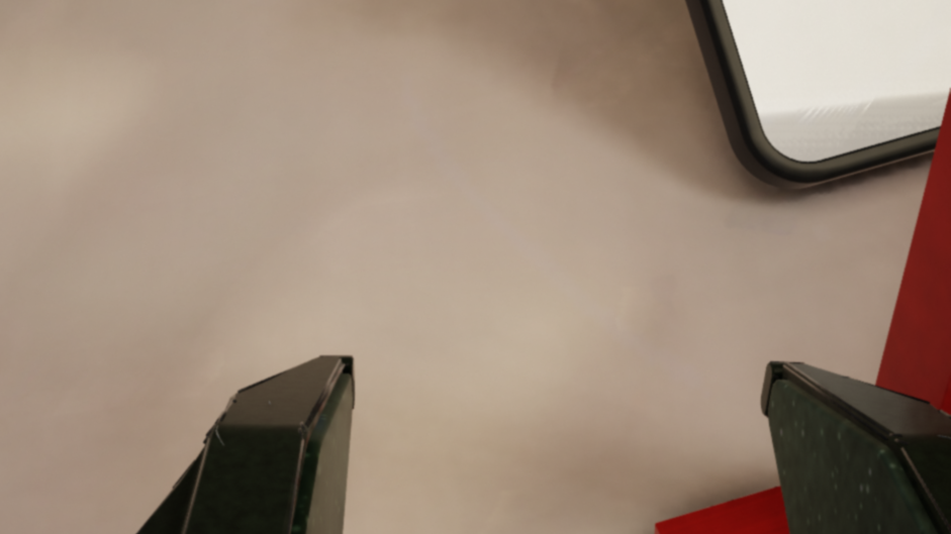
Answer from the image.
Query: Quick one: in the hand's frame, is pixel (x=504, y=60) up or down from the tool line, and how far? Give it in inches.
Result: 1.4in down
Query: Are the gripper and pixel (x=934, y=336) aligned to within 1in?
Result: nope
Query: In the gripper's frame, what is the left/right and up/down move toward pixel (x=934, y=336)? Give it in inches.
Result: 2.1in right and 0.7in down
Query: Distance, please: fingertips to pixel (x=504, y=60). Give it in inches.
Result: 7.7in
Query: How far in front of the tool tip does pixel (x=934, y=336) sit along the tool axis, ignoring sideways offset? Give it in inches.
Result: 1.4in
